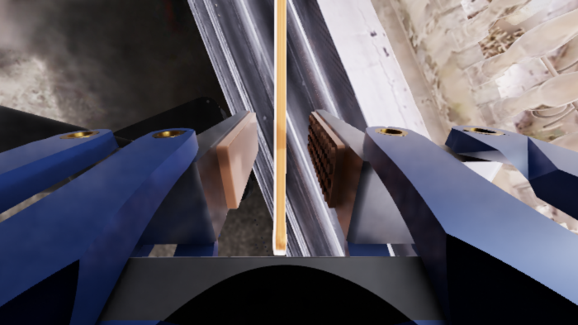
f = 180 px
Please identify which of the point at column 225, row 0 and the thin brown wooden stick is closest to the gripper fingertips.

The thin brown wooden stick

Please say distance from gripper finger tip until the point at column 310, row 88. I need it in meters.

0.067 m

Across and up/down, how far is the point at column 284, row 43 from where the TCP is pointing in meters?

Right 0.001 m and up 0.044 m

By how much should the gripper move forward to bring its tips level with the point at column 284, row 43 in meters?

0.044 m

